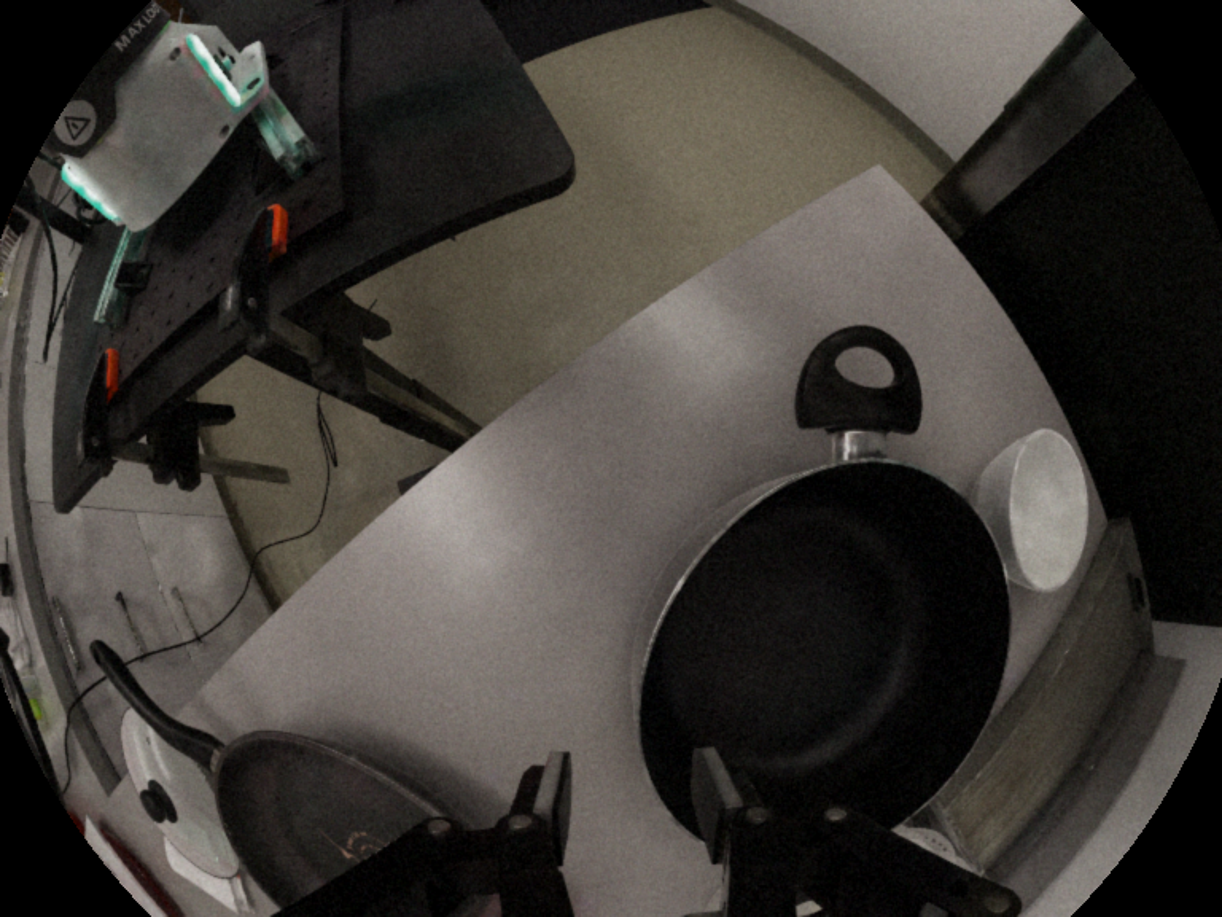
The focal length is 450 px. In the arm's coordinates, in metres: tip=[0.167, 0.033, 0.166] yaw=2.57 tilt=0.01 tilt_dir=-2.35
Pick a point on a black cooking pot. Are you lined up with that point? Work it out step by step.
Black cooking pot: pixel (872, 709)
Where the gripper would land: (620, 640)
Error right in the image ≈ 0.203 m
Error up in the image ≈ -0.075 m
Image right, in the arm's axes = (cos(yaw), sin(yaw)) = (cos(2.57), sin(2.57)) = (-0.841, 0.541)
Image up, in the arm's axes = (-sin(yaw), cos(yaw)) = (-0.541, -0.841)
Move = error right × image right + error up × image up = 0.203 × (-0.841, 0.541) + (-0.075) × (-0.541, -0.841) = (-0.130, 0.173) m
New position = tip + move = (0.167, 0.033) + (-0.130, 0.173) = (0.037, 0.206) m
Distance to move = √((-0.130)² + 0.173²) = 0.216 m
Lined up (within 0.02 m)? 0.216 ≥ 0.02, so no
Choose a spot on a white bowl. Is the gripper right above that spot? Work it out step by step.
White bowl: pixel (1023, 529)
Where the gripper would land: (620, 640)
Error right in the image ≈ 0.382 m
Error up in the image ≈ 0.059 m
Image right, in the arm's axes = (cos(yaw), sin(yaw)) = (cos(2.57), sin(2.57)) = (-0.841, 0.541)
Image up, in the arm's axes = (-sin(yaw), cos(yaw)) = (-0.541, -0.841)
Move = error right × image right + error up × image up = 0.382 × (-0.841, 0.541) + 0.059 × (-0.541, -0.841) = (-0.353, 0.157) m
New position = tip + move = (0.167, 0.033) + (-0.353, 0.157) = (-0.186, 0.190) m
Distance to move = √((-0.353)² + 0.157²) = 0.386 m
Lined up (within 0.02 m)? 0.386 ≥ 0.02, so no
